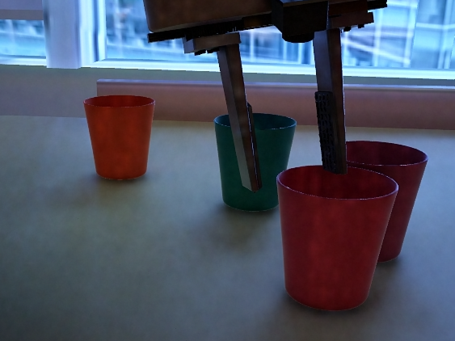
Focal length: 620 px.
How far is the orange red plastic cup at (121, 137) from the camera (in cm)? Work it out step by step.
Actual size ≈ 6.3 cm
Edges: (90, 137), (150, 137)
Size in the image = 150 - 90 = 60 px
Depth = focal length · actual size / size in the image = 620 · 6.3 / 60 = 65.1 cm
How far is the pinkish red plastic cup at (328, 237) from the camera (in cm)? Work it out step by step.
Actual size ≈ 6.3 cm
Edges: (281, 235), (383, 241)
Size in the image = √((383 - 281)² + (241 - 235)²) = 102 px
Depth = focal length · actual size / size in the image = 620 · 6.3 / 102 = 38.3 cm
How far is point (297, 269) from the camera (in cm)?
39.6
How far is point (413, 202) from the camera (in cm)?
45.9
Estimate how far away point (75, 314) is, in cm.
39.2
